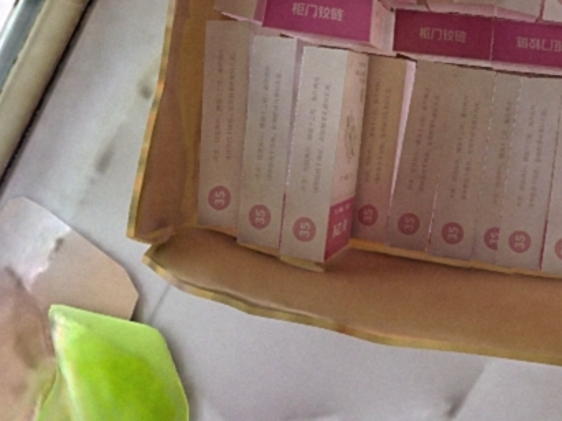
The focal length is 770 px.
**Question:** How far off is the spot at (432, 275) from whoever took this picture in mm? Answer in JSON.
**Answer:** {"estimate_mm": 469}

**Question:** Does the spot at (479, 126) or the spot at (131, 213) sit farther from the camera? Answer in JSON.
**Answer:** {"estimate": "spot at (479, 126)"}

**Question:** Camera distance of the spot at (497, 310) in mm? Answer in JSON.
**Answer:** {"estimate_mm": 411}

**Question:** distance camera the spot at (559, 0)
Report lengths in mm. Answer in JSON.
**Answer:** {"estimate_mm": 454}

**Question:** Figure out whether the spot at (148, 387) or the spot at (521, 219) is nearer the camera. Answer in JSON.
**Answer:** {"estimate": "spot at (521, 219)"}

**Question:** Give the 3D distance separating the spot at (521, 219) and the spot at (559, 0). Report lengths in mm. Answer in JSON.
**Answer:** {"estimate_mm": 140}

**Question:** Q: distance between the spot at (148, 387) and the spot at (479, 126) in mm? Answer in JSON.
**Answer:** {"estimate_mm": 444}

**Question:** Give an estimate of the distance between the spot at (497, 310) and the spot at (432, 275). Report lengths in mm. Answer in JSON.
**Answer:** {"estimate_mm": 64}

